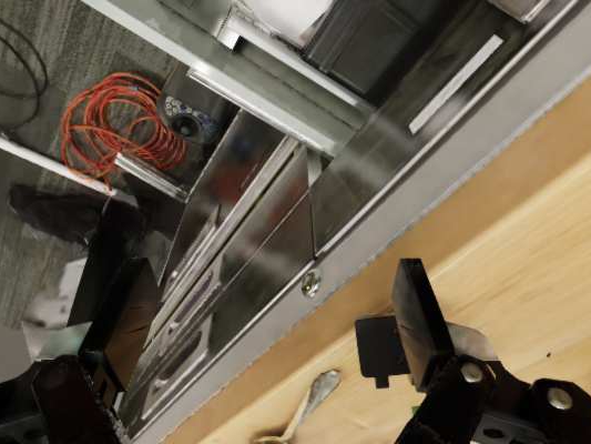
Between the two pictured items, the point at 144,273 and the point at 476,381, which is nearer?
the point at 476,381

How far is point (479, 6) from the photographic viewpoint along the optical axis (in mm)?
237

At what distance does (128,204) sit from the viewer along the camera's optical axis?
4.107ft

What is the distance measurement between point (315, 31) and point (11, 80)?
1127mm

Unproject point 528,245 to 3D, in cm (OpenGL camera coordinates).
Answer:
(10.4, -1.1, -17.1)

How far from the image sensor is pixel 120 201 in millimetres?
1243

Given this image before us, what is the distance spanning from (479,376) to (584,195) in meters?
0.105

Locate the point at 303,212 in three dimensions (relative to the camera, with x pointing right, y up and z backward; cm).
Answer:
(0.7, 0.9, -34.5)

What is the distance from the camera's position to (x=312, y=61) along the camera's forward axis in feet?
1.031

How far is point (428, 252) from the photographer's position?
0.193 m

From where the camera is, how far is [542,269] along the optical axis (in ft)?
0.597

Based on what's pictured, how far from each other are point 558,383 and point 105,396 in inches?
4.54

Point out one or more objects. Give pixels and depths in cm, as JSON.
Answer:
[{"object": "drawer", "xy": [417, 115], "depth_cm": 24.5}, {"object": "metal spoon", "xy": [315, 392], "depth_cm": 25.6}]

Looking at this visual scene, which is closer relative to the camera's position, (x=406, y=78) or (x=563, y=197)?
(x=563, y=197)

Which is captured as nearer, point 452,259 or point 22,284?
point 452,259

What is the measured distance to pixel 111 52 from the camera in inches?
40.12

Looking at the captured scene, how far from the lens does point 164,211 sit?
4.533 feet

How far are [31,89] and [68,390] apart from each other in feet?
4.176
